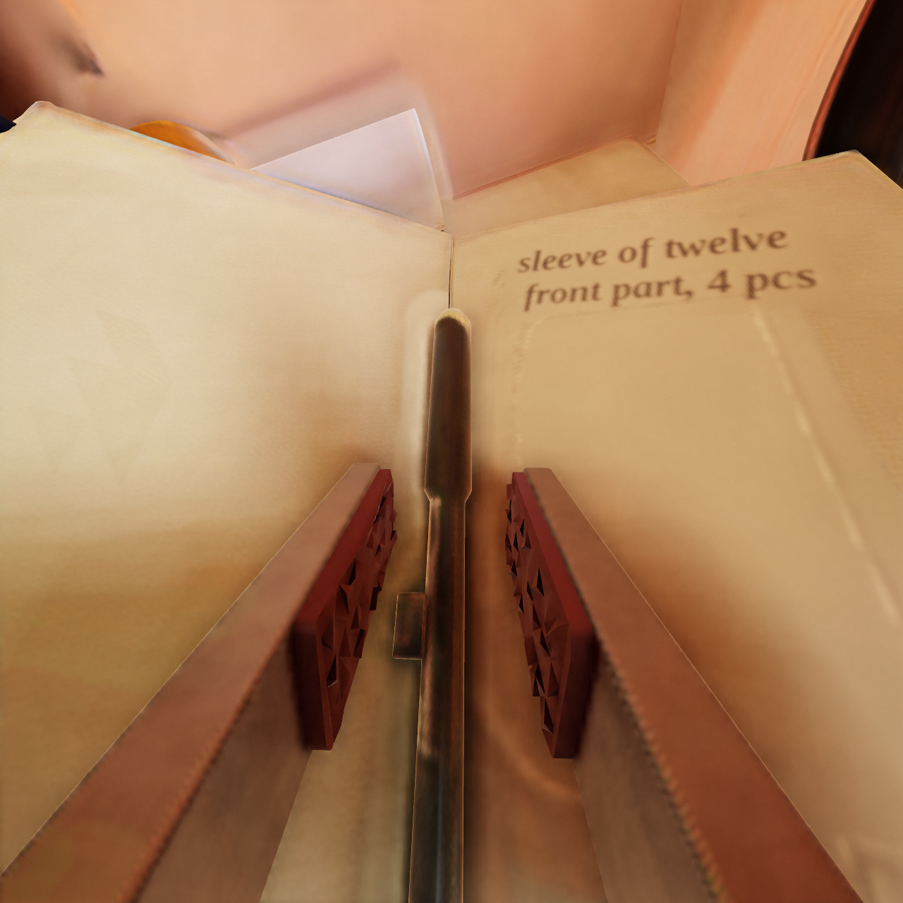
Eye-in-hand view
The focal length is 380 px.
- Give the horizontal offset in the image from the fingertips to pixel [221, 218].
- 7.6 cm to the left, more or less.
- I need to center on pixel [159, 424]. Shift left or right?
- From what I can see, left.
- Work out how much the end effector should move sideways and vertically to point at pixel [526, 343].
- 2.2 cm to the right and 2.9 cm up.
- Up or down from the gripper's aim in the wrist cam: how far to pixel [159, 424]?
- About 1.1 cm up.
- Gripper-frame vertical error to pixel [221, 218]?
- 6.7 cm up in the tool frame.
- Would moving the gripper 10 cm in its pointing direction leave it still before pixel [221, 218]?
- No
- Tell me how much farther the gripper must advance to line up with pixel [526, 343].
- About 5.5 cm.
